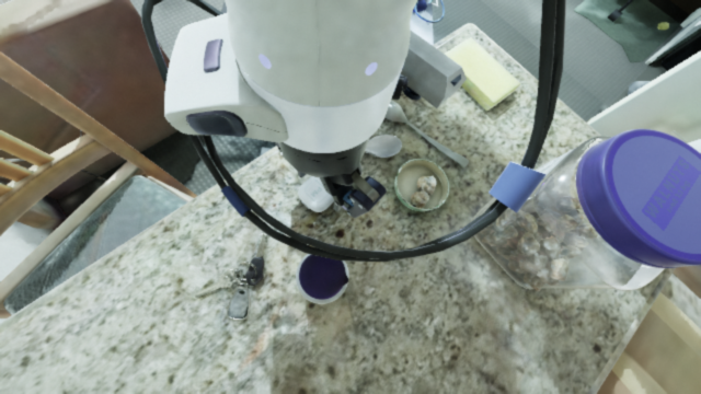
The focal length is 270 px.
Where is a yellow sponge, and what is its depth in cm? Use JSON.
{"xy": [493, 83], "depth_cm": 42.7}
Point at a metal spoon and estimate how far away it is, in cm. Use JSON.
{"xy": [397, 116], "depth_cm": 40.3}
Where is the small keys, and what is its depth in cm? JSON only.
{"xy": [228, 280], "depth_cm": 31.5}
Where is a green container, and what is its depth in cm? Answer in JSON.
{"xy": [414, 170], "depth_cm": 38.7}
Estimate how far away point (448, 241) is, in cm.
14.6
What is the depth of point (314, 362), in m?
0.301
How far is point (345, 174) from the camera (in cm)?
22.9
